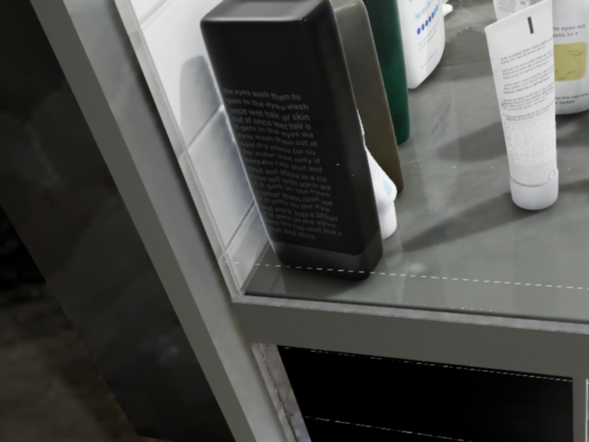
Checking: how far is the white tube @ (514, 45) from the black bottle @ (296, 91)? Reply in plain English. They're about 12.5 centimeters apart.
How far does the black bottle @ (296, 91) lie from the point of view of this shot? Reply in plain English. About 38.2 centimeters from the camera.
the white tube @ (514, 45) or the spot at (87, 133) nearer to camera
Reply in plain English. The white tube @ (514, 45) is the nearer one.
Does the spot at (360, 258) fall at a range of less than 100 centimeters from the camera? Yes.
How far is the spot at (360, 258) away from the spot at (357, 223)? Reply in plain English. Estimated: 2.5 centimeters.
Guess how far the spot at (67, 364) is from the lens. Reply in plain English. 192.8 centimeters.
Which has the lower depth value, the spot at (211, 420) or the spot at (239, 26)? Reply in plain English. That would be the spot at (239, 26).
